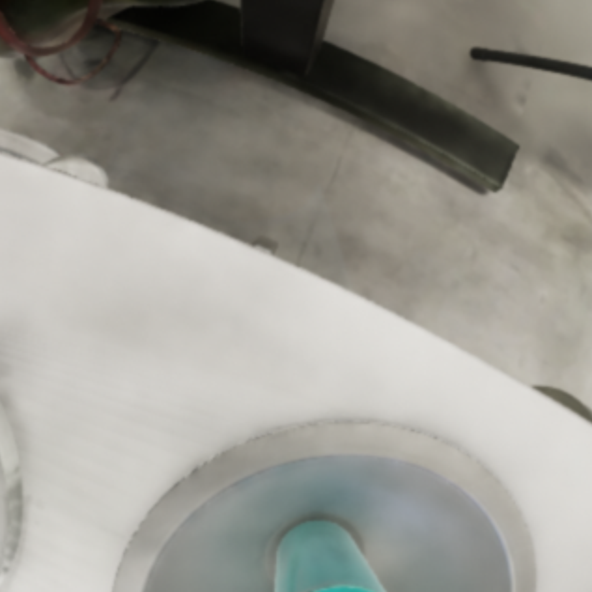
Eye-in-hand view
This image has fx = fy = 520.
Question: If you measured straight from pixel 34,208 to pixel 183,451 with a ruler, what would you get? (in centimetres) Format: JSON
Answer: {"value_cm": 9.3}

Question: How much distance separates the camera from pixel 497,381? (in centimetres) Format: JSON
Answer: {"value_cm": 16.5}

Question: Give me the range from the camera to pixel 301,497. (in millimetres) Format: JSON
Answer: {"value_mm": 215}

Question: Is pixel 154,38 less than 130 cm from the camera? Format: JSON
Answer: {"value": true}

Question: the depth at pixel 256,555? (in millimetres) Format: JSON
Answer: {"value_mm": 216}

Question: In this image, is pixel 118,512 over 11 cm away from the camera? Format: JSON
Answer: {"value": true}

